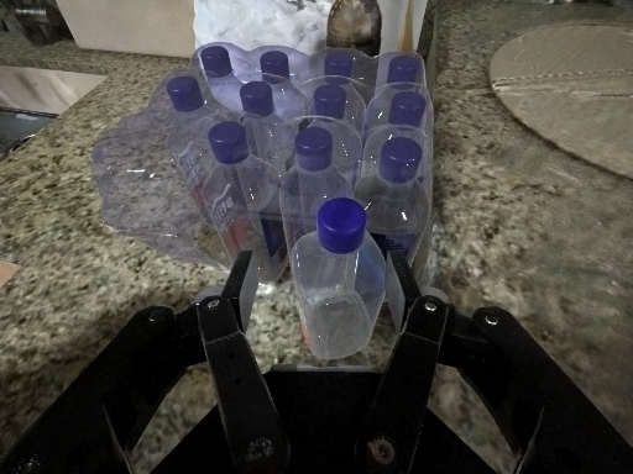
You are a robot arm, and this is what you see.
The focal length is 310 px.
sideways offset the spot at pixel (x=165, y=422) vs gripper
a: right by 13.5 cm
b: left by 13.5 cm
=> b
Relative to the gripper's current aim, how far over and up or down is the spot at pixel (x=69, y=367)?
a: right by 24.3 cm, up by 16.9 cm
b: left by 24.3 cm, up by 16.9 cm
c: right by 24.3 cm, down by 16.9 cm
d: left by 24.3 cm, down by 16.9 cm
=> d
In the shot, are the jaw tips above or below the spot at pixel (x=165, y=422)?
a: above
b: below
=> a
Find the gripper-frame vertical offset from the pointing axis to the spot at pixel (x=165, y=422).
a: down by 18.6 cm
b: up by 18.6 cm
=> a
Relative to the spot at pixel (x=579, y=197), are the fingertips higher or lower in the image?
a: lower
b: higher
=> a
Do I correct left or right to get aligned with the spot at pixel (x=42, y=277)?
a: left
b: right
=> a
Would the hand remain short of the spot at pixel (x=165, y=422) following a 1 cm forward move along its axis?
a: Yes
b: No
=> a
